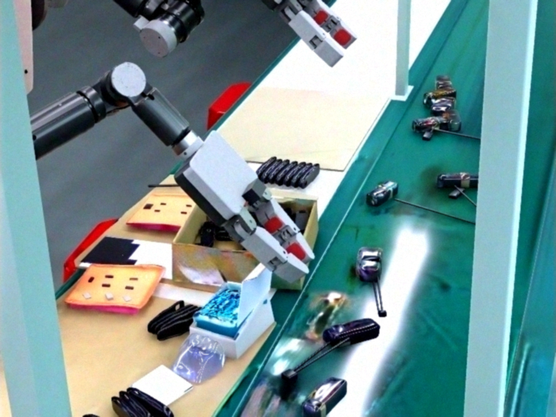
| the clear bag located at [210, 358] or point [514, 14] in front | point [514, 14] |
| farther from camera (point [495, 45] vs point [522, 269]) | point [522, 269] |
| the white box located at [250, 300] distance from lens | 1.8 m |
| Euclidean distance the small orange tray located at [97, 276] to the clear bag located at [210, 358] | 0.4 m |
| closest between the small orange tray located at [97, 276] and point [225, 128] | the small orange tray located at [97, 276] |
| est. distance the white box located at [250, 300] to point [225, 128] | 1.0 m |
